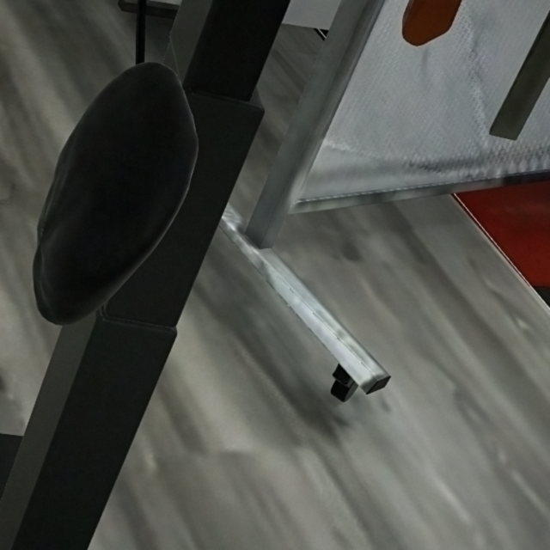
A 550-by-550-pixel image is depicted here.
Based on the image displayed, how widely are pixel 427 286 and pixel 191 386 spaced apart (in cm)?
56.9

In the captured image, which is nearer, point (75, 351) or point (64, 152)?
point (64, 152)

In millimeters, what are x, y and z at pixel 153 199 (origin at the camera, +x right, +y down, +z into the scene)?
(-45, -28, 488)

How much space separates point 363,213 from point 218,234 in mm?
329

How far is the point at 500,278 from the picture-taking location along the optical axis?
2233mm

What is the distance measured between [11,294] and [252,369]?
0.337 metres

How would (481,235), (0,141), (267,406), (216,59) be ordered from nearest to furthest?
(216,59)
(267,406)
(0,141)
(481,235)

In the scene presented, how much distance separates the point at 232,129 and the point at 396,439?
42.49 inches

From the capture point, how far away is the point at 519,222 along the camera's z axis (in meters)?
2.434

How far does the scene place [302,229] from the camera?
83.83 inches

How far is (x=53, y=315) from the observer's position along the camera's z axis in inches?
21.04

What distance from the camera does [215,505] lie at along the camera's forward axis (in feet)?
5.022

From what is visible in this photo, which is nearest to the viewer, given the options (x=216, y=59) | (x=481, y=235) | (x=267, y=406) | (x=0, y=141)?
(x=216, y=59)

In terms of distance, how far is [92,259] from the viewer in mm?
493

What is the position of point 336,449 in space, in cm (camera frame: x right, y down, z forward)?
(8.0, 22.6, 169.7)

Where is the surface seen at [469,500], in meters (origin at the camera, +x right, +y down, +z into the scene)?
(0.255, 0.295, 1.708)

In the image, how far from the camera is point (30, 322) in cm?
168.5

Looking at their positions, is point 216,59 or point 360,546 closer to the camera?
point 216,59

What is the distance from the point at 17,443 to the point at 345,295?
0.844 meters

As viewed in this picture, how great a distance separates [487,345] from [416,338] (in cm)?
13.1

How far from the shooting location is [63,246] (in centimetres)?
50.9

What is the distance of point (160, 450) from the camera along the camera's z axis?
1.574 metres

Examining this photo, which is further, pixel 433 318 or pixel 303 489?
pixel 433 318
